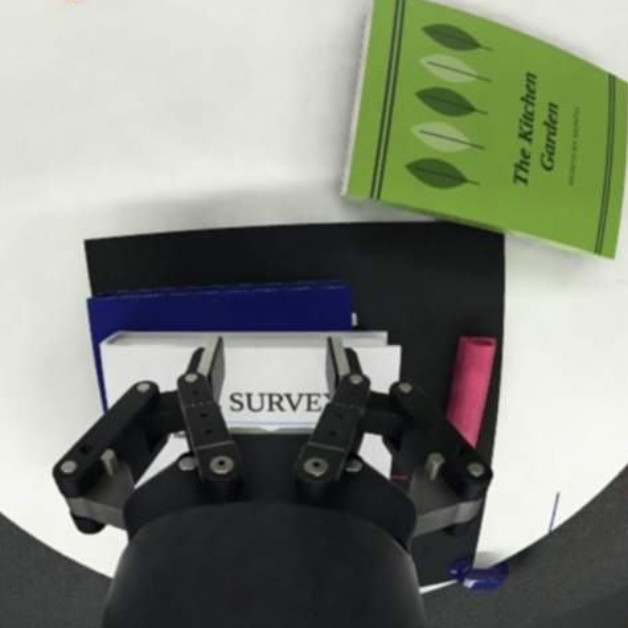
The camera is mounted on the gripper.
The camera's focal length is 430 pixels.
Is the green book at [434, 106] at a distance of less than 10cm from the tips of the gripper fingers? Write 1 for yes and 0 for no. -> 0
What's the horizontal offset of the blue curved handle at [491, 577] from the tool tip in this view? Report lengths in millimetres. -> 247mm to the right
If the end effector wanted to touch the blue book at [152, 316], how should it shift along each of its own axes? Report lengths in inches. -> 3.3in to the left; 0.5in down; 2.7in forward
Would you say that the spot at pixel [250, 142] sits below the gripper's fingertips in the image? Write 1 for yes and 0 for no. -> 0
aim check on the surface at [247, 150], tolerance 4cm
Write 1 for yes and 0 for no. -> 0
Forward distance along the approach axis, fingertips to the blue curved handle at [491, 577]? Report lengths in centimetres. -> 6.0cm
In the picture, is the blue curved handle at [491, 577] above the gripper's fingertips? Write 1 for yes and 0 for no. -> 0
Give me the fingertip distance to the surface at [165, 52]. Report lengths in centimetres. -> 28.6cm
